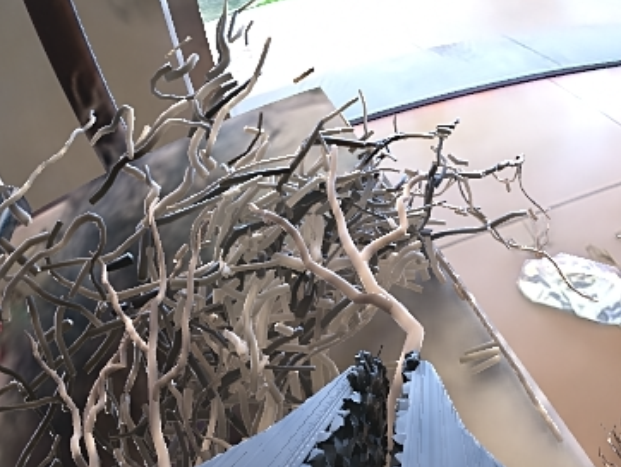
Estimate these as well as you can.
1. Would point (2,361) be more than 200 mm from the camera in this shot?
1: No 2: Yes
2
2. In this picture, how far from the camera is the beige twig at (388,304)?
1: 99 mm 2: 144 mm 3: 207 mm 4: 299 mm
1
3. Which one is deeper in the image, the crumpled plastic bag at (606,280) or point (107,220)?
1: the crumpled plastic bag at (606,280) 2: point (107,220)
1
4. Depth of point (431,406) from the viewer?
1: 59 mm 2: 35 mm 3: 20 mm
1
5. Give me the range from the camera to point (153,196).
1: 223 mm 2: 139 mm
1
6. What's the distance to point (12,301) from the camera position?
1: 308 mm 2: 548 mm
1
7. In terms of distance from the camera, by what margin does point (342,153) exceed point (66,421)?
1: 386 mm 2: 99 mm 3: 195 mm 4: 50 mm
2
